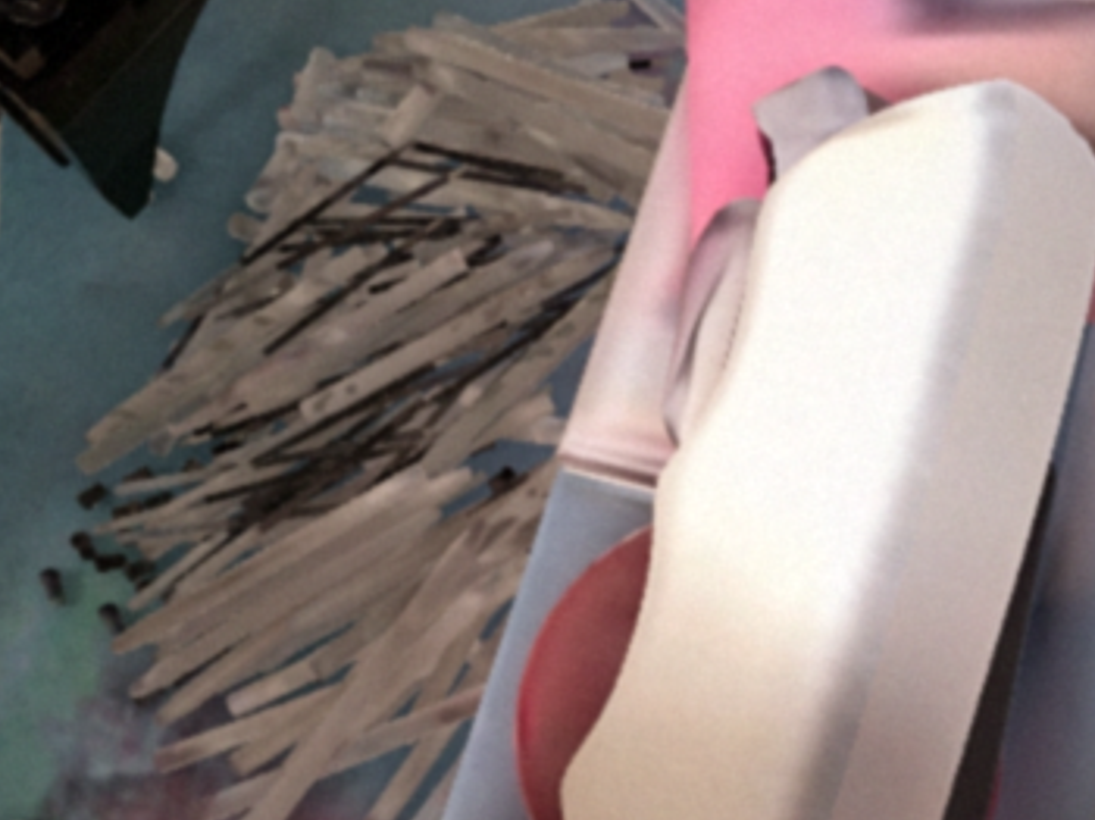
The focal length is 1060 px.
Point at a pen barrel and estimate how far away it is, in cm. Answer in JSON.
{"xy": [320, 342], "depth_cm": 39.4}
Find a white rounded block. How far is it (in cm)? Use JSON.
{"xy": [908, 586], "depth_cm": 14.0}
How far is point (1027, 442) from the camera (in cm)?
14.4
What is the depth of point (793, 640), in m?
0.146
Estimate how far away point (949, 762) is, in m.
0.144
